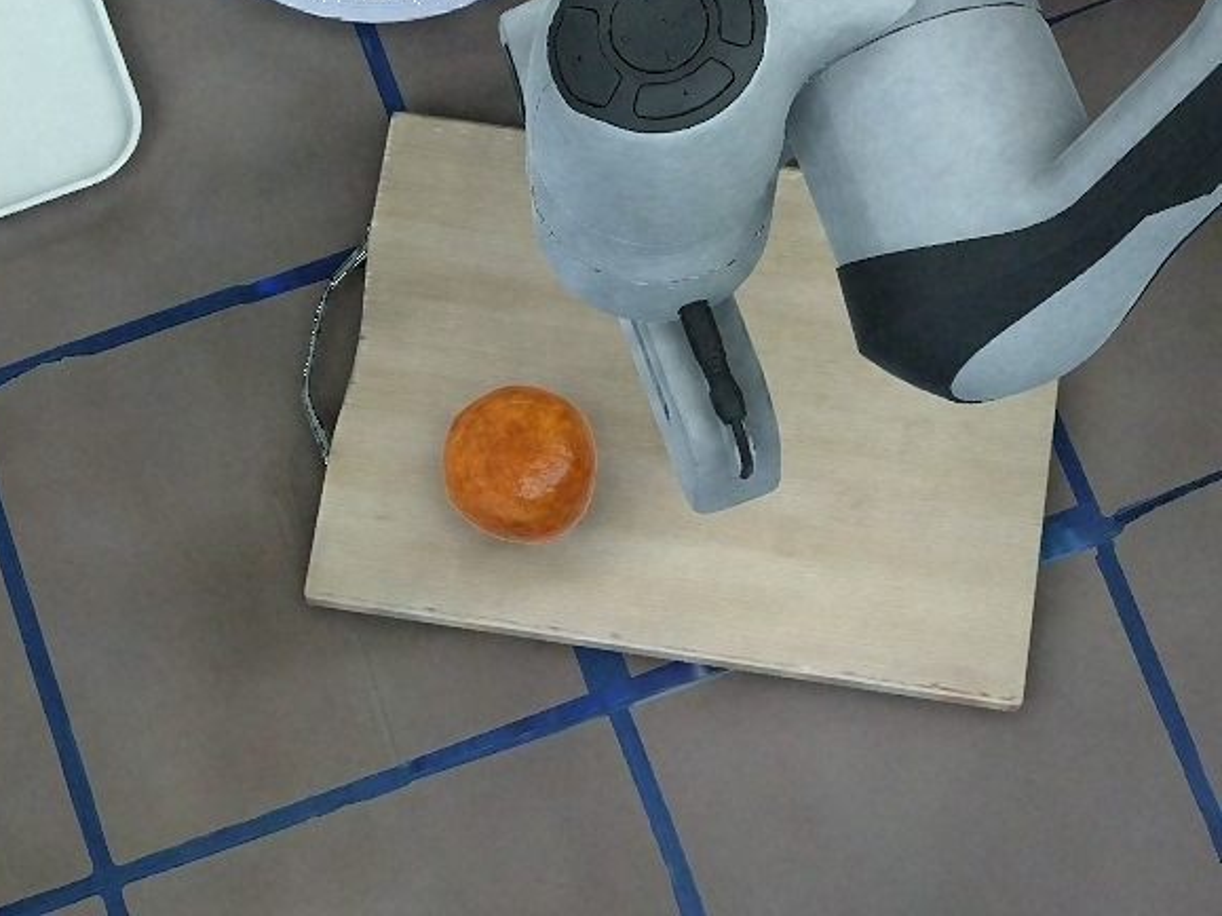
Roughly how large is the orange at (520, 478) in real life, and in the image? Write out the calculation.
Real size ~ 7.1 cm
Opposite edges: (520, 384), (520, 542)
Size in the image = 542 - 384 = 158 px
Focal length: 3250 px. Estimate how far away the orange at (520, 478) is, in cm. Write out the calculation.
Depth = focal length * real size / size in the image = 3250 * 7.1 / 158 = 146.0 cm
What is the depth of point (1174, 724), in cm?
147.7
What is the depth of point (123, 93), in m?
1.569
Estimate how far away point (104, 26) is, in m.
1.576
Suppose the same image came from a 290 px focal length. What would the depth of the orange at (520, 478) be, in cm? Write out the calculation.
Depth = focal length * real size / size in the image = 290 * 7.1 / 158 = 13.0 cm
